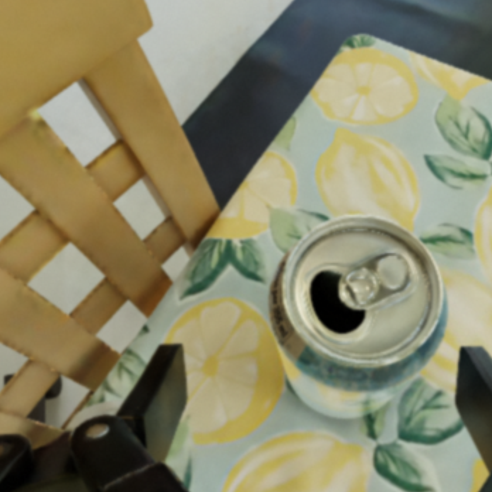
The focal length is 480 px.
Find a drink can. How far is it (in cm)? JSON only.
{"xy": [366, 318], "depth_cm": 16.0}
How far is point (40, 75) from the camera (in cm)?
20.2
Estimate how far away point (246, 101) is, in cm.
130.8
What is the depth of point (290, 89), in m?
1.321
